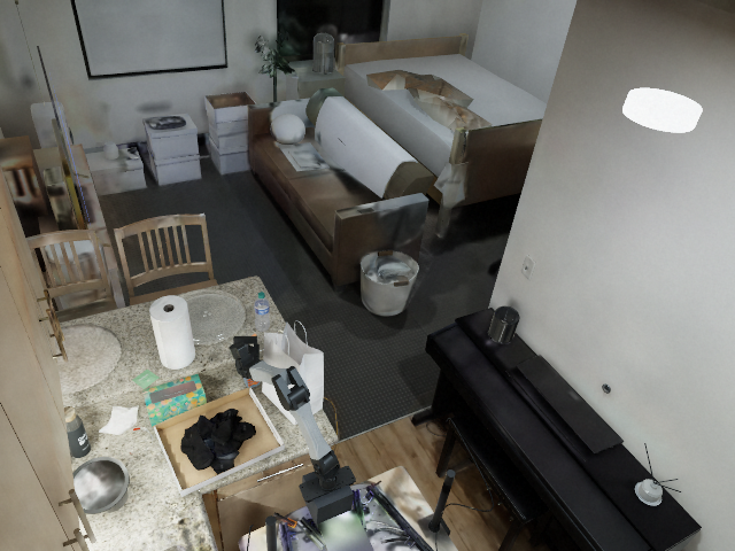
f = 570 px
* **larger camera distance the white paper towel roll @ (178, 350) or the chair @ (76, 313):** chair
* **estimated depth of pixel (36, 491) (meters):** 0.98
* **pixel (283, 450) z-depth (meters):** 2.22
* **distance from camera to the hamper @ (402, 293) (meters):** 4.01
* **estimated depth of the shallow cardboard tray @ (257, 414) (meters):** 2.34
